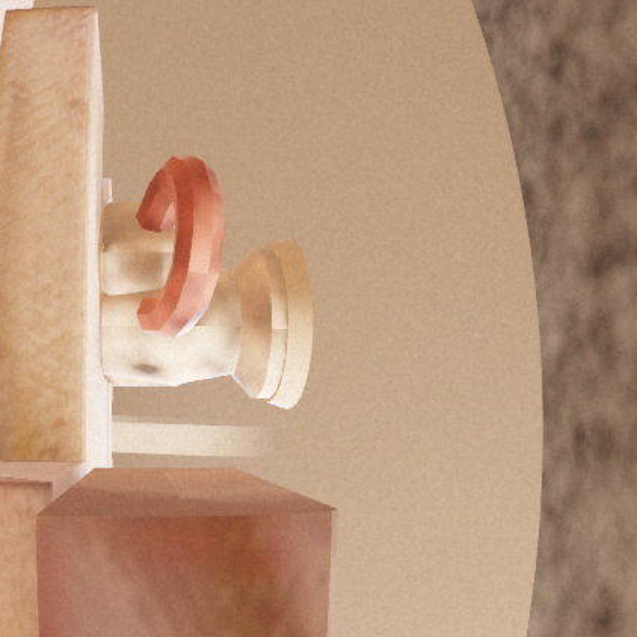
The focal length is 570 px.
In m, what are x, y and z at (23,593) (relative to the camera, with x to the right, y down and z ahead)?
(-0.059, 0.058, 0.096)

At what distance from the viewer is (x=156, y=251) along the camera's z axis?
268 millimetres

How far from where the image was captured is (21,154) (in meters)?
0.21

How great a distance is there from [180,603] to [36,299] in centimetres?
16.0

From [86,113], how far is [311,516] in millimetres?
205

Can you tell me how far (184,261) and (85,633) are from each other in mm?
178

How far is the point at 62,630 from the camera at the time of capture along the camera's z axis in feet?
0.22

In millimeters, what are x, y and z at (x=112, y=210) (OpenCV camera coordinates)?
(-107, -59, 282)

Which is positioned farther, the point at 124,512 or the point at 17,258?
the point at 17,258

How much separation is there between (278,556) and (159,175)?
8.39 inches

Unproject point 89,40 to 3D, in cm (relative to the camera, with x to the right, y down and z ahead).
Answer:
(-9.7, -13.2, 22.6)

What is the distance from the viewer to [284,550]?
7.9 centimetres

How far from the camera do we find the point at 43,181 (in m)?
0.21

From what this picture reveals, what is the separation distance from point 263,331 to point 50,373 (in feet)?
0.40

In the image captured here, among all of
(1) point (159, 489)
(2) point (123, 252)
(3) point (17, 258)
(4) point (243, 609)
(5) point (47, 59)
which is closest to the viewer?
(4) point (243, 609)

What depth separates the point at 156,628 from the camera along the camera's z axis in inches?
2.79

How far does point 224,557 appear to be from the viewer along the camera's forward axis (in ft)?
0.25

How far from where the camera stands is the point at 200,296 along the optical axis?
9.29 inches

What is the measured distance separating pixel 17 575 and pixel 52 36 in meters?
0.23

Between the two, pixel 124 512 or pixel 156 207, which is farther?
pixel 156 207

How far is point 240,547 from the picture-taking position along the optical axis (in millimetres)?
77

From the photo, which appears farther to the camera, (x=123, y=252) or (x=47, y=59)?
(x=123, y=252)

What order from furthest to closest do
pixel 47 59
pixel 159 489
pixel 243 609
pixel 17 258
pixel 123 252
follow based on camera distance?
pixel 123 252 → pixel 47 59 → pixel 17 258 → pixel 159 489 → pixel 243 609
